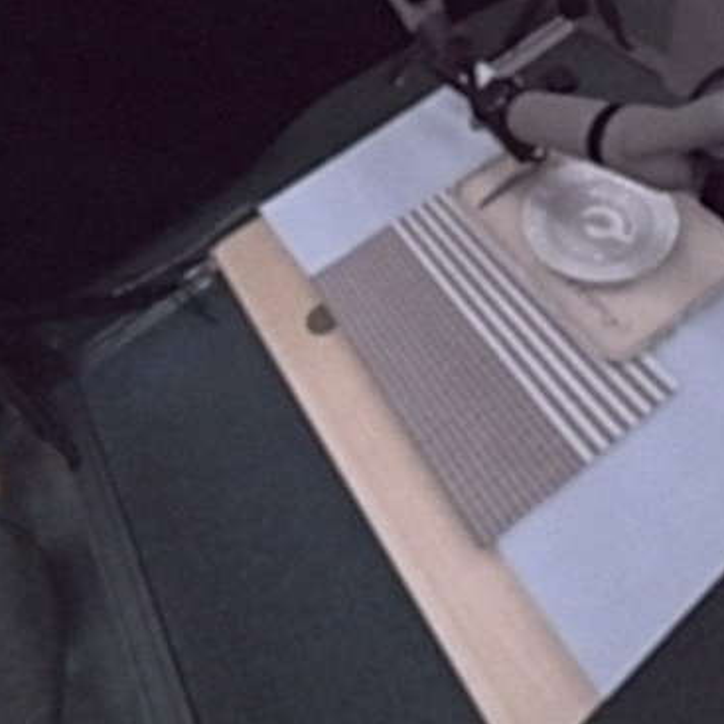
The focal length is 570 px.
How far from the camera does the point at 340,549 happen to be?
4.580ft

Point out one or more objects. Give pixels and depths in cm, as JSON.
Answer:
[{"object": "white round plate", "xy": [622, 231], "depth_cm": 73.3}]

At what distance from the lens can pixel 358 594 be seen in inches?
53.22

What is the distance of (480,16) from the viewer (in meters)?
1.95

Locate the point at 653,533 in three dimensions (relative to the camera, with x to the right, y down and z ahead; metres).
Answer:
(0.317, 0.168, 0.622)

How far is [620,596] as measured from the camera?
2.019 ft

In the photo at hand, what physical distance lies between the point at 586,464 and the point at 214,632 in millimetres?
1011

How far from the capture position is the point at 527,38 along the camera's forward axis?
5.904 feet

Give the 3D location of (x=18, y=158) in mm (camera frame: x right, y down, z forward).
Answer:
(-863, -561, 1547)

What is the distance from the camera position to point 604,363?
0.69 m

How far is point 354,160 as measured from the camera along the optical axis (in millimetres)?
951

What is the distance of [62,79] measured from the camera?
143.9 cm

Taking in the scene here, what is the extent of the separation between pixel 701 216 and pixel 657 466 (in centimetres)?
35.2
